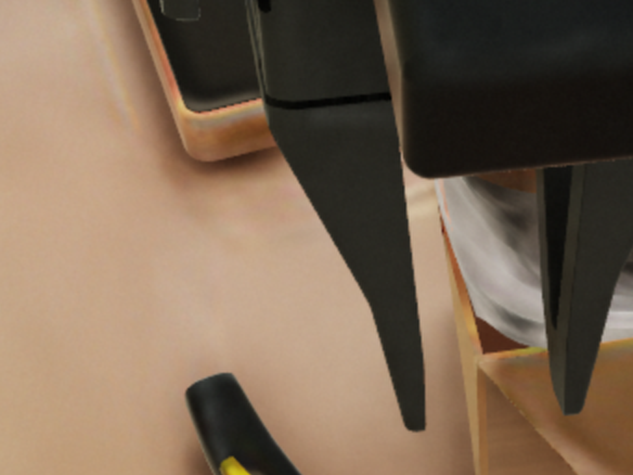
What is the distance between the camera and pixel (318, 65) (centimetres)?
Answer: 39.0 centimetres
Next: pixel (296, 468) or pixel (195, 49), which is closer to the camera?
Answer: pixel (296, 468)
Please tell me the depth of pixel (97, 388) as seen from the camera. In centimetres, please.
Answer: 66.7 centimetres
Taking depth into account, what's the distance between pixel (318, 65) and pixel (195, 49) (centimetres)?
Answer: 33.7 centimetres
